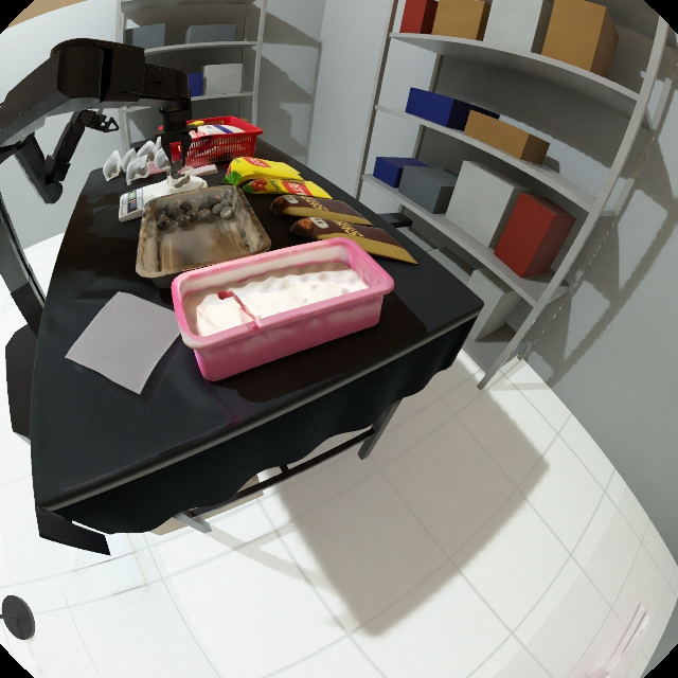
Please tell me whether the red basket at (252, 140) or the flat rectangular sheet at (116, 344) is farther from the camera.
A: the flat rectangular sheet
B: the red basket
B
Please tell me whether the point at (230, 252) or the pink container at (328, 297) is farther from the camera.
A: the point at (230, 252)
B: the pink container at (328, 297)
A
Please tell me whether the point at (550, 344) or the brown pouch at (396, 251) is farther from the camera.
A: the point at (550, 344)
B: the brown pouch at (396, 251)
A
Please tell me whether the point at (655, 388) or the point at (369, 125) is farther from the camera.
A: the point at (369, 125)
B: the point at (655, 388)
A
Please tell me whether the point at (613, 402) or the point at (446, 345) is farther from the camera.
A: the point at (613, 402)
B: the point at (446, 345)
A
Please compute the straight-line distance between the flat rectangular sheet at (116, 344) and the pink container at (328, 297).
A: 167 mm
B: 539 mm
C: 300 mm
D: 969 mm
C
Tell me the distance from the viewpoint to the point at (408, 124).
A: 1652 mm
B: 4608 mm
C: 3274 mm
D: 2326 mm
A
